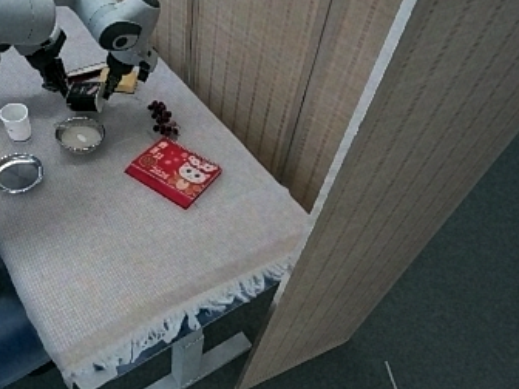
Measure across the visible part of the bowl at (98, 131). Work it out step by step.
True size ≈ 12.3 cm
Opposite edges: (57, 142), (103, 138)
Apparent size = √((103 - 57)² + (142 - 138)²) = 46 px
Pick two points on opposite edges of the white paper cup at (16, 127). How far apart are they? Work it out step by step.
True size ≈ 10.6 cm
Opposite edges: (12, 103), (19, 143)
Apparent size = √((19 - 12)² + (143 - 103)²) = 41 px
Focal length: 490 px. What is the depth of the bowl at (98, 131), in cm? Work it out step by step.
Depth = focal length × true size / apparent size = 490 × 12.3 / 46 = 131.0 cm
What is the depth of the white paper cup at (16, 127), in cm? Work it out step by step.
Depth = focal length × true size / apparent size = 490 × 10.6 / 41 = 126.7 cm
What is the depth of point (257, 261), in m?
1.190
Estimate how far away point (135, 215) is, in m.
1.243
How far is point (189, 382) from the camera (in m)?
1.751
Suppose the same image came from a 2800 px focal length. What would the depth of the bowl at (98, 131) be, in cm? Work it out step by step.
Depth = focal length × true size / apparent size = 2800 × 12.3 / 46 = 748.7 cm
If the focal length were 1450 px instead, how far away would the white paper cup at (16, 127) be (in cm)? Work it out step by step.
Depth = focal length × true size / apparent size = 1450 × 10.6 / 41 = 374.9 cm
